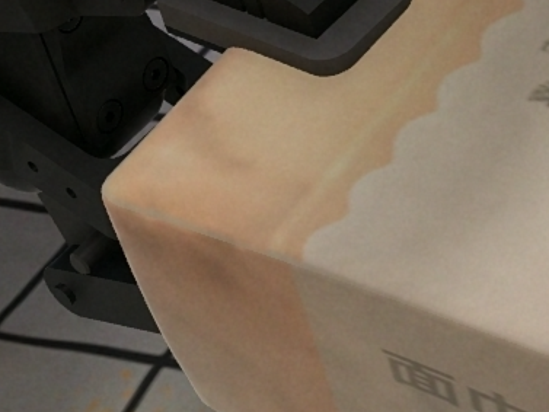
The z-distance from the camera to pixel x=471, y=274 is 0.438 metres.
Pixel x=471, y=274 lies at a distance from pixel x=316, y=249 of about 0.025 metres.
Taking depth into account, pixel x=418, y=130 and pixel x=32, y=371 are 0.246 metres apart.
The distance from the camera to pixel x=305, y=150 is 0.465 metres.
